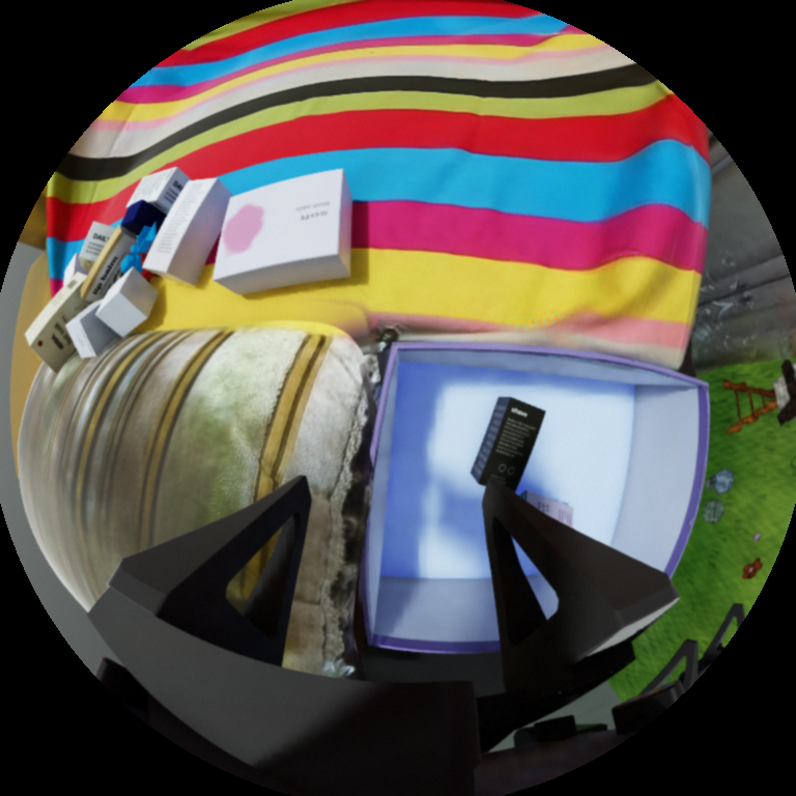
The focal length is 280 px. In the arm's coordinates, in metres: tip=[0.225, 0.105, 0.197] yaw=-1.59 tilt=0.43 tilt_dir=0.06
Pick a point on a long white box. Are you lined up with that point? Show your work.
Long white box: pixel (185, 252)
Going straight down, the gripper lands at: (406, 432)
Error right in the image ≈ -0.165 m
Error up in the image ≈ 0.144 m
Image right, in the arm's axes = (cos(yaw), sin(yaw)) = (cos(-1.59), sin(-1.59)) = (-0.019, -1.000)
Image up, in the arm's axes = (-sin(yaw), cos(yaw)) = (1.000, -0.019)
Move = error right × image right + error up × image up = -0.165 × (-0.019, -1.000) + 0.144 × (1.000, -0.019) = (0.147, 0.162) m
New position = tip + move = (0.225, 0.105) + (0.147, 0.162) = (0.372, 0.267) m
Distance to move = √(0.147² + 0.162²) = 0.219 m
Lined up (within 0.02 m)? 0.219 ≥ 0.02, so no
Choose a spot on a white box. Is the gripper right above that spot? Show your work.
White box: pixel (266, 226)
Going straight down, the gripper lands at: (406, 432)
Error right in the image ≈ -0.084 m
Error up in the image ≈ 0.141 m
Image right, in the arm's axes = (cos(yaw), sin(yaw)) = (cos(-1.59), sin(-1.59)) = (-0.019, -1.000)
Image up, in the arm's axes = (-sin(yaw), cos(yaw)) = (1.000, -0.019)
Move = error right × image right + error up × image up = -0.084 × (-0.019, -1.000) + 0.141 × (1.000, -0.019) = (0.143, 0.081) m
New position = tip + move = (0.225, 0.105) + (0.143, 0.081) = (0.368, 0.186) m
Distance to move = √(0.143² + 0.081²) = 0.164 m
Lined up (within 0.02 m)? 0.164 ≥ 0.02, so no
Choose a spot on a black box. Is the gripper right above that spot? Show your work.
Black box: pixel (514, 451)
Going straight down, the gripper lands at: (406, 432)
Error right in the image ≈ 0.098 m
Error up in the image ≈ -0.012 m
Image right, in the arm's axes = (cos(yaw), sin(yaw)) = (cos(-1.59), sin(-1.59)) = (-0.019, -1.000)
Image up, in the arm's axes = (-sin(yaw), cos(yaw)) = (1.000, -0.019)
Move = error right × image right + error up × image up = 0.098 × (-0.019, -1.000) + (-0.012) × (1.000, -0.019) = (-0.014, -0.098) m
New position = tip + move = (0.225, 0.105) + (-0.014, -0.098) = (0.211, 0.007) m
Distance to move = √((-0.014)² + (-0.098)²) = 0.099 m
Lined up (within 0.02 m)? 0.099 ≥ 0.02, so no
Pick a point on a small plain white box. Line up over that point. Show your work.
Small plain white box: pixel (133, 293)
Going straight down, the gripper lands at: (406, 432)
Error right in the image ≈ -0.220 m
Error up in the image ≈ 0.119 m
Image right, in the arm's axes = (cos(yaw), sin(yaw)) = (cos(-1.59), sin(-1.59)) = (-0.019, -1.000)
Image up, in the arm's axes = (-sin(yaw), cos(yaw)) = (1.000, -0.019)
Move = error right × image right + error up × image up = -0.220 × (-0.019, -1.000) + 0.119 × (1.000, -0.019) = (0.123, 0.218) m
New position = tip + move = (0.225, 0.105) + (0.123, 0.218) = (0.348, 0.323) m
Distance to move = √(0.123² + 0.218²) = 0.250 m
Lined up before the move (within 0.02 m)? 0.250 ≥ 0.02, so no
